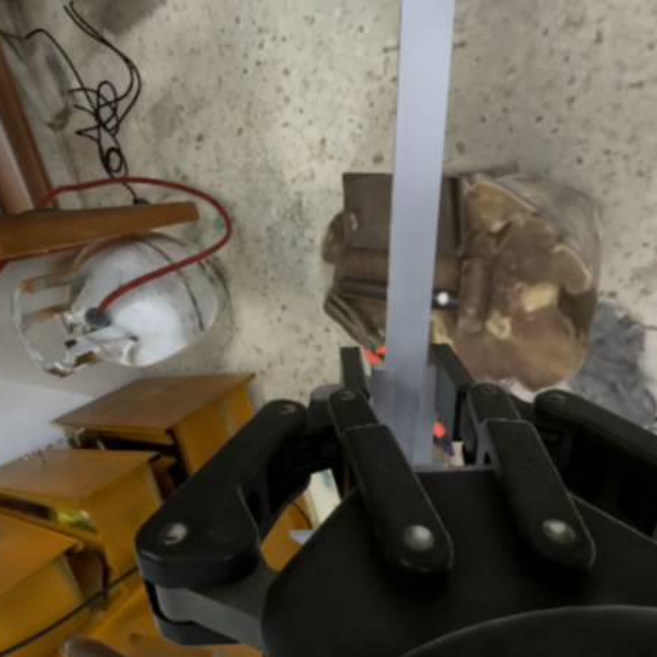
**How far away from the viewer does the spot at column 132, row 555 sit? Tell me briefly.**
I'd say 77.4 cm.

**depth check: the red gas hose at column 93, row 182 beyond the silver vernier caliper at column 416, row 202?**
yes

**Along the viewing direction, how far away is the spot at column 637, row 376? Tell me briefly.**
I'd say 68.3 cm.

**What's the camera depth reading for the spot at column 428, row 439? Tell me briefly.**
Somewhere near 17.6 cm.

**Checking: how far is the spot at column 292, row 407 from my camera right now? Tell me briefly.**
The camera is 12.6 cm from the spot at column 292, row 407.

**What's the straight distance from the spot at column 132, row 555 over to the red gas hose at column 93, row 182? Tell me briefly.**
Roughly 78.0 cm.

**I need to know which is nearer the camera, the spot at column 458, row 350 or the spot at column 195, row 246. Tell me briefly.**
It's the spot at column 458, row 350.

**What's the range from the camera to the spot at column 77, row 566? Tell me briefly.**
I'd estimate 87.5 cm.

